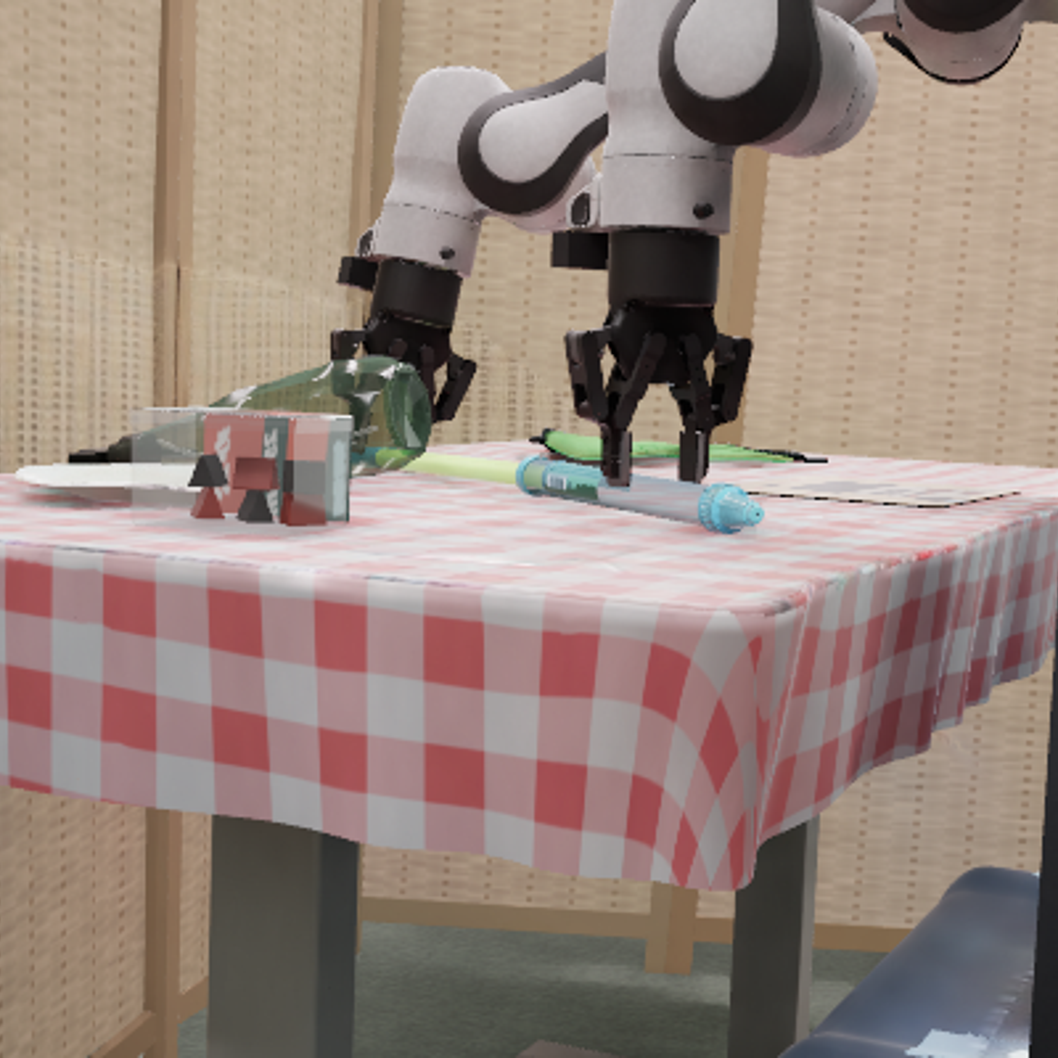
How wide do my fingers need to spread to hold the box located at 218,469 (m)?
0.06 m
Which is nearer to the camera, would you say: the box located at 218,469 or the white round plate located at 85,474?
the box
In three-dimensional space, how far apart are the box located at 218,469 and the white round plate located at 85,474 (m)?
0.31 m
